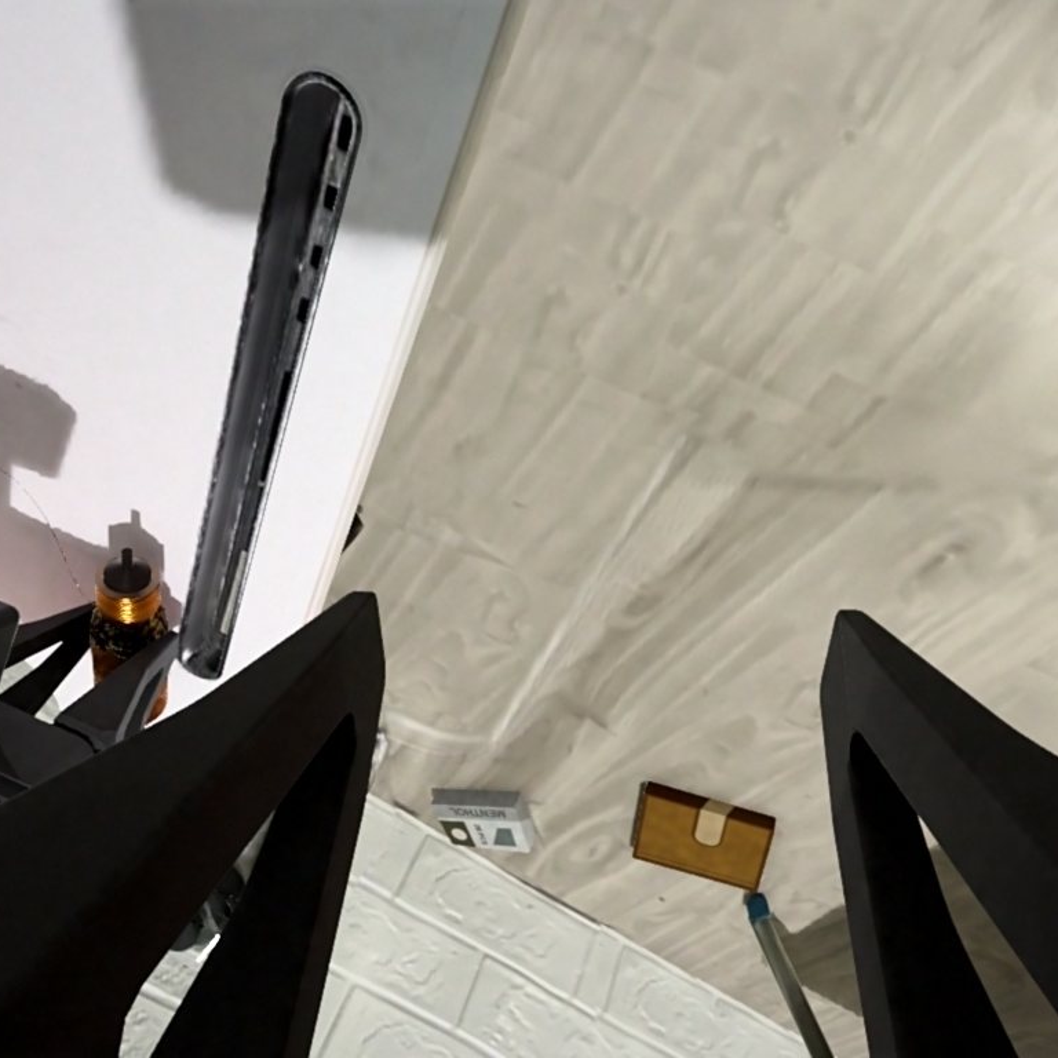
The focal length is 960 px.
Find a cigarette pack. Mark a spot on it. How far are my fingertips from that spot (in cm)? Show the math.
Where the fingertips would meet: pixel (605, 639), depth ≈ 11.8 cm
Cigarette pack: pixel (485, 817), depth ≈ 88.8 cm
Ahead = object depth - fingertip depth = 88.8 - 11.8 = 77.0 cm
Right of the fingertips ≈ -10.6 cm
Down from the fingertips ≈ 25.5 cm
Total distance = sqrt(ahead^2 + right^2 + down^2) = sqrt(77.0^2 + (-10.6)^2 + 25.5^2) = 81.8 cm
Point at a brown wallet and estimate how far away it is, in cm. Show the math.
Location: (718, 835)
Opposite edges: (639, 818), (767, 855)
Apparent size = sqrt((767 - 639)^2 + (855 - 818)^2) = 133 px
Physical size ≈ 11.4 cm
Depth = focal length * physical size / apparent size = 960 * 11.4 / 133 = 82.3 cm
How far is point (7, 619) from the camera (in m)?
0.264
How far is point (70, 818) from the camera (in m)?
0.063
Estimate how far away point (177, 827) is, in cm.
6.5
